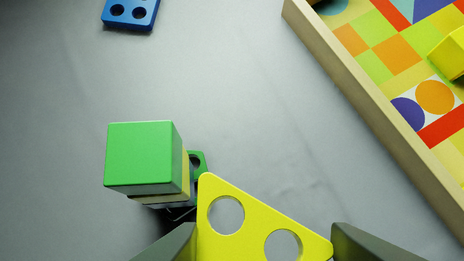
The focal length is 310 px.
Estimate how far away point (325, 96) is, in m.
0.249
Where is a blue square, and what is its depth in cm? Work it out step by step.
Position in the image: (147, 6)
Edge pixels: (101, 15), (156, 15)
Apparent span = 156 - 101 = 55 px
Real span ≈ 4.7 cm
Depth = focal length × real span / apparent span = 310 × 4.7 / 55 = 26.5 cm
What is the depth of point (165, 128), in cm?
13.7
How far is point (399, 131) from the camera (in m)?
0.209
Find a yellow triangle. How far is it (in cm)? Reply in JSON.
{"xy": [260, 223], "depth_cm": 10.2}
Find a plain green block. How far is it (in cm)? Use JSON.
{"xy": [148, 170], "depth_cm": 13.1}
